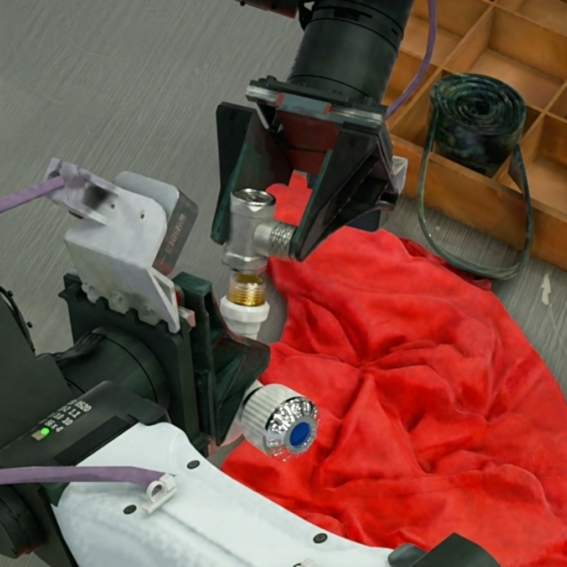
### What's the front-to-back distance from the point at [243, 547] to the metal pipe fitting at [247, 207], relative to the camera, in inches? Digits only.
11.3

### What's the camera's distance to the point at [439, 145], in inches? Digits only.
48.5

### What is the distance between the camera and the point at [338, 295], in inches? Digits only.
45.2

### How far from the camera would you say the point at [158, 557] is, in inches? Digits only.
26.4

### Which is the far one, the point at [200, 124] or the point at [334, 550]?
point at [200, 124]

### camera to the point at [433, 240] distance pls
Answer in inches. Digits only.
47.2

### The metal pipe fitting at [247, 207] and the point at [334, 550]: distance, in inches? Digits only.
13.1

